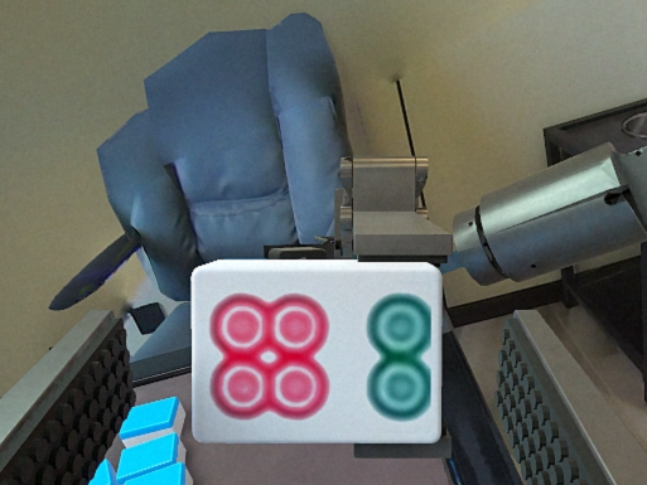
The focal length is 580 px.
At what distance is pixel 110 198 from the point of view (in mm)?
1322

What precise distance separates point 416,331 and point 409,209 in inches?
3.66

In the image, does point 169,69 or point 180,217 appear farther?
point 180,217

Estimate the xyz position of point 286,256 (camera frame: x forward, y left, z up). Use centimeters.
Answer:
(26.2, 1.6, -0.6)

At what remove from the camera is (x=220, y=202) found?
1.220 metres

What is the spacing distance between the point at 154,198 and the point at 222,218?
0.158 meters

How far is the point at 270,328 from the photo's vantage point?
119 mm

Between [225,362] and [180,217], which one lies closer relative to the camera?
[225,362]

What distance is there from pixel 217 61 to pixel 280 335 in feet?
3.791

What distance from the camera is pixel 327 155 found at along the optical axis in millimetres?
1215

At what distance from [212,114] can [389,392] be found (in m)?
1.122

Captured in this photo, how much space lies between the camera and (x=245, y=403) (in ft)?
0.392

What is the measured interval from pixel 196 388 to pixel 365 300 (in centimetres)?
3.9

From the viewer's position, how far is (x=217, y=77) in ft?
3.882

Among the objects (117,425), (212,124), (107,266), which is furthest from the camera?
(107,266)

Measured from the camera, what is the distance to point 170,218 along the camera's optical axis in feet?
4.223

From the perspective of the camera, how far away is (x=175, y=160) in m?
1.165

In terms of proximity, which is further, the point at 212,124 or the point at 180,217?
the point at 180,217

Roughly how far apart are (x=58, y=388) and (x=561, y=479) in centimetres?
7.7

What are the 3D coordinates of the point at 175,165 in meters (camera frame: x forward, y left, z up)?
(1.172, 0.296, 0.155)

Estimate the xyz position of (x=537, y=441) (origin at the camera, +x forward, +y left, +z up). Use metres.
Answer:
(0.089, -0.033, -0.031)

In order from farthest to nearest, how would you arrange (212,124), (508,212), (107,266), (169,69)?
(107,266) > (212,124) > (169,69) > (508,212)

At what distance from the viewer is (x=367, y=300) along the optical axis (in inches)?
4.62
